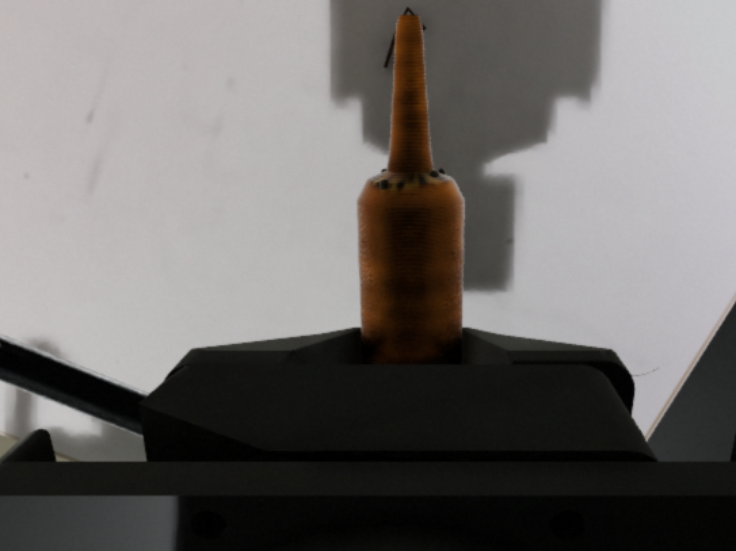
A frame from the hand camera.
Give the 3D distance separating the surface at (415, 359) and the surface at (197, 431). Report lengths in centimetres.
The distance is about 7.5 cm.
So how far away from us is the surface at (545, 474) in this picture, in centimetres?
Looks like 6.2 cm.
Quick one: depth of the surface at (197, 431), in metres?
Around 0.079 m.
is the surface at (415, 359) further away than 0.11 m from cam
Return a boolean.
true
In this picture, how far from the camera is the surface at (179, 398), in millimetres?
Roughly 83 mm.
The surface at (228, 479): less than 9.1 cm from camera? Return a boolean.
true
